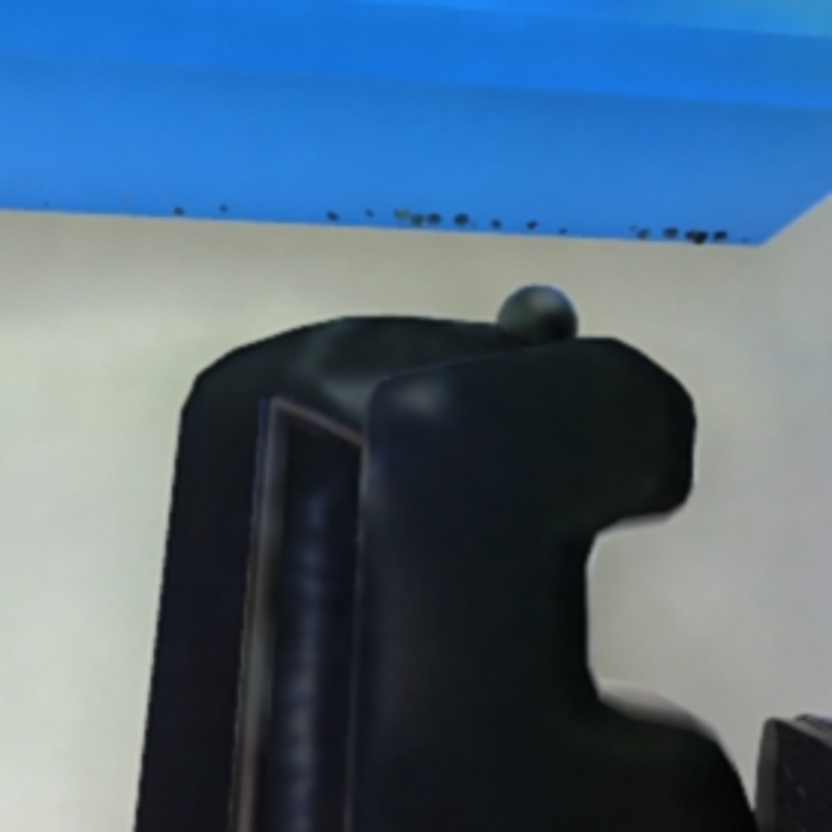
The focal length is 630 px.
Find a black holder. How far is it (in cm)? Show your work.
Position in the image: (372, 513)
Endpoints: (144, 723), (707, 723)
Size in pixels = 707 − 144 = 563 px
True size ≈ 5.5 cm
Depth = focal length × true size / size in pixels = 630 × 5.5 / 563 = 6.2 cm
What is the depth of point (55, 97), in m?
0.078
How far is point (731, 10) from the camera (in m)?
0.055
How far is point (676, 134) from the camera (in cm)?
8.6
